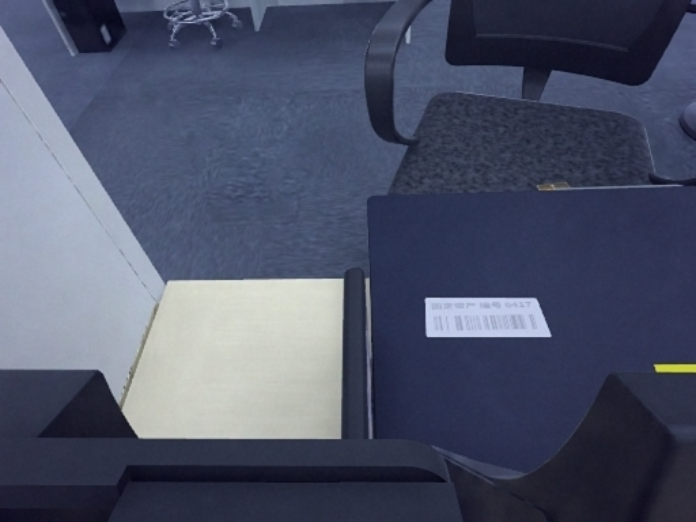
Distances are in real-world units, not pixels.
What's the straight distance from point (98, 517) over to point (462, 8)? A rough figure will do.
103 cm.

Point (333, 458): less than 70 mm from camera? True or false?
True.

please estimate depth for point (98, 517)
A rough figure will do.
4 cm.

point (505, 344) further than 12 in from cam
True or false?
False.

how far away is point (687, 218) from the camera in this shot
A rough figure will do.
28 cm.

